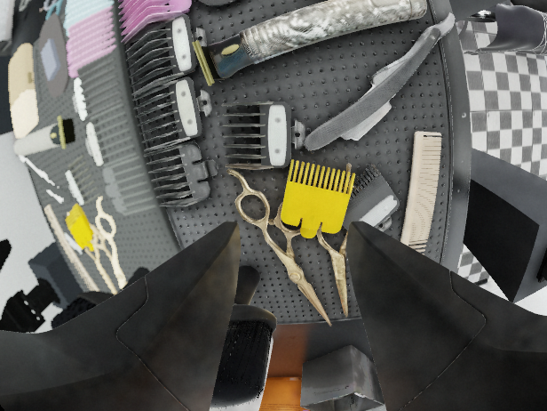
So how far away from us is the dark grey open box seen at column 329, row 390 in this picture? Answer in cm.

22.5 centimeters.

So how far away from us is the cream comb seen at column 418, row 225 in this picture? Answer in cm.

17.7 centimeters.

Tell me whether the silver engraved trimmer seen at column 321, row 26 is closer to the camera than the black clipper guard seen at column 178, row 36.

Yes.

Which sits further from the lens, the spot at pixel column 68, row 248 or the spot at pixel column 441, row 153?

The spot at pixel column 441, row 153.

Is distance camera to the spot at pixel column 352, row 248 smaller than 3 centimeters?

No.

Kindly provide the distance between the silver engraved trimmer seen at column 321, row 26 and the black clipper guard seen at column 178, row 36. Answer in cm.

10.5 centimeters.

What's the camera depth reading for the spot at pixel column 327, row 342? Answer in cm.

26.9 centimeters.

Please estimate how far the cream comb seen at column 418, row 225 lies from the spot at pixel column 390, row 10. Answer in cm.

16.3 centimeters.

